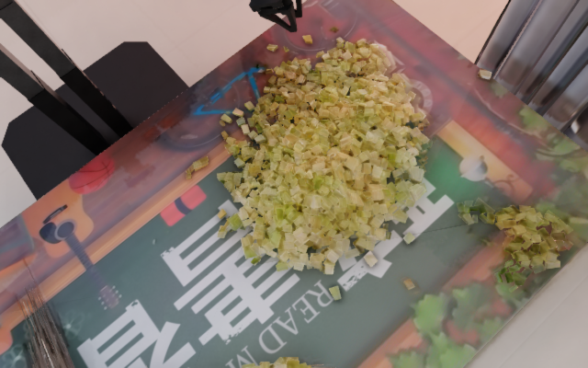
Camera-wise, the spot at pixel (107, 132) or the spot at pixel (194, 219), which is closer?
Answer:
spot at pixel (194, 219)
In terms of depth, which comes first from the camera: the spot at pixel (575, 120) or the spot at pixel (373, 322)?
Answer:
spot at pixel (373, 322)
Which one is more distant from the lens: the spot at pixel (507, 155) or the spot at pixel (38, 46)?
Answer:
spot at pixel (38, 46)
